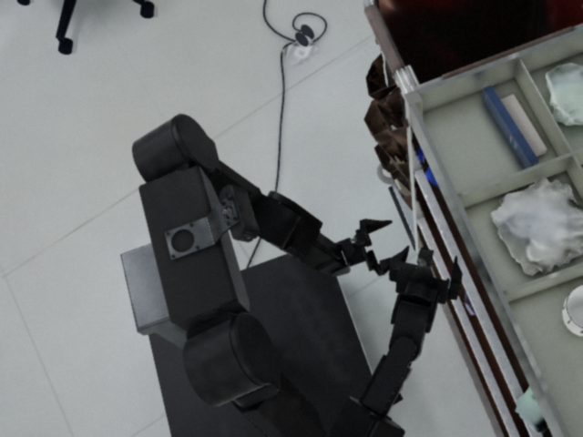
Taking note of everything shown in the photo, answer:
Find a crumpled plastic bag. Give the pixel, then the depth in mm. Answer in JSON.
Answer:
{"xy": [551, 227], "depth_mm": 1216}

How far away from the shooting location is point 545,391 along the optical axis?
3.577ft

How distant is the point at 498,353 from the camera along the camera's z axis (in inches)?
55.38

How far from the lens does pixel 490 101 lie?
133.5 centimetres

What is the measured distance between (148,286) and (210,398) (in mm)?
271

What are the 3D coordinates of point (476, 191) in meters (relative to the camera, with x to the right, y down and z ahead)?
(0.332, -0.048, 1.246)

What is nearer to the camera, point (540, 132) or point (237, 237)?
point (237, 237)

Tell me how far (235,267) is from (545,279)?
0.52m

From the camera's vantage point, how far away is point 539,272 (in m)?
1.23

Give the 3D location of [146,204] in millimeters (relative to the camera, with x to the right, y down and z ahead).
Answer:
(-249, -24, 1190)

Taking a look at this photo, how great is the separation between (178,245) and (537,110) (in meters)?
0.72

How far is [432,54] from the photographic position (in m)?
1.76

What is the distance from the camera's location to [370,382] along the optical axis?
129.6 centimetres

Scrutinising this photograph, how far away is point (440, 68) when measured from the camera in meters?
1.83

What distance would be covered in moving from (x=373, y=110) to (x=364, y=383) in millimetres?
762

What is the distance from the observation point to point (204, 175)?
1.23 meters

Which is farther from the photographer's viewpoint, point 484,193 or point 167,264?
point 484,193

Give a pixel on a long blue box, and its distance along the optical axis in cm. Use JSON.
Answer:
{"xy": [530, 157], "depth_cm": 127.5}

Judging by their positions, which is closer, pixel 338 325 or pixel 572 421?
pixel 572 421
